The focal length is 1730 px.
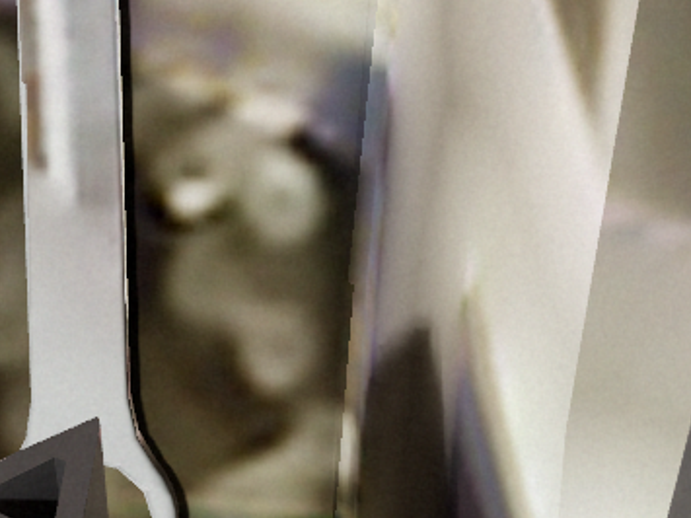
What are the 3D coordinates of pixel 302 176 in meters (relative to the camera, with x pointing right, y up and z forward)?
(-0.005, 0.010, 0.209)

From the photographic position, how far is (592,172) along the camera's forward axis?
146 mm

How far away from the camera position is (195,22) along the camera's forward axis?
205mm

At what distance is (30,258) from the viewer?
7.99 inches

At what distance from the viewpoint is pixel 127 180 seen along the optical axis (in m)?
0.207

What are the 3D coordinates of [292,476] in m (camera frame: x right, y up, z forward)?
(-0.007, -0.027, 0.214)

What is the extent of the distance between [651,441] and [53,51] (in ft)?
0.291

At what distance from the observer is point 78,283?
20.3 cm

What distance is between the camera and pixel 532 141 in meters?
0.159

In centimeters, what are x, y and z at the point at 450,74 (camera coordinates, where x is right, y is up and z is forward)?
(1.1, 1.9, 18.2)

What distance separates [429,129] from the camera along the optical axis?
187mm

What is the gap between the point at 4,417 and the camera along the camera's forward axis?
0.689 feet

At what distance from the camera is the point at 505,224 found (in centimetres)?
16.4

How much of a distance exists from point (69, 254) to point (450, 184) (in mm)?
50
